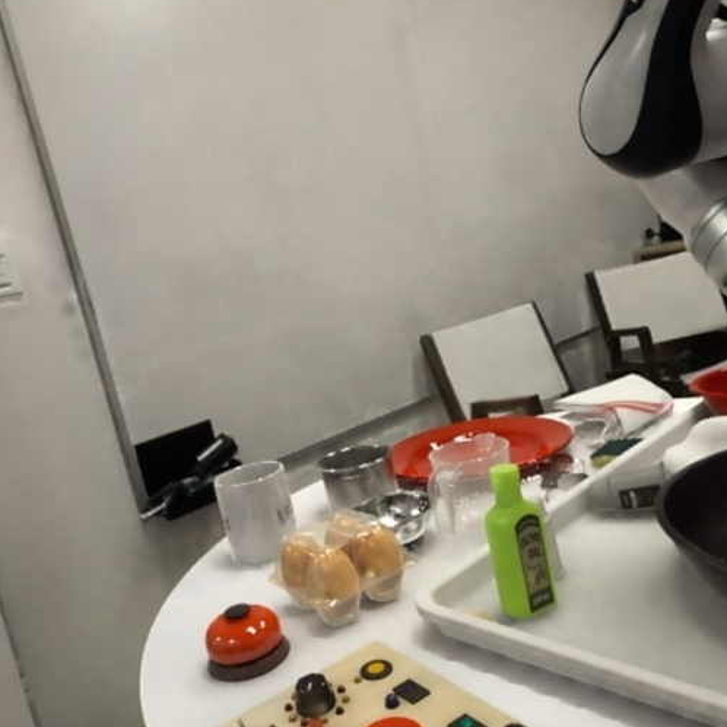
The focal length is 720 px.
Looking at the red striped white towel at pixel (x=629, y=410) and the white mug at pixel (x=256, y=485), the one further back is the red striped white towel.
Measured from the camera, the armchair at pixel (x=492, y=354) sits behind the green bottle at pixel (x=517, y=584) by 166.8 cm.
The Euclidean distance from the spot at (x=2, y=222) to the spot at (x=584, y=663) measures 141.1 cm.
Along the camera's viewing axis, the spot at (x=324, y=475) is 87.4 cm out.
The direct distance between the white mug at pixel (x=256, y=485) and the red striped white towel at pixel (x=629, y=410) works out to 50.0 cm.
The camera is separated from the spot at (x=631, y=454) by 80.8 cm.
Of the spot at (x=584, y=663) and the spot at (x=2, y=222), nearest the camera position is the spot at (x=584, y=663).
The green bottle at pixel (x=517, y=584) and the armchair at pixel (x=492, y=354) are 170.1 cm apart.
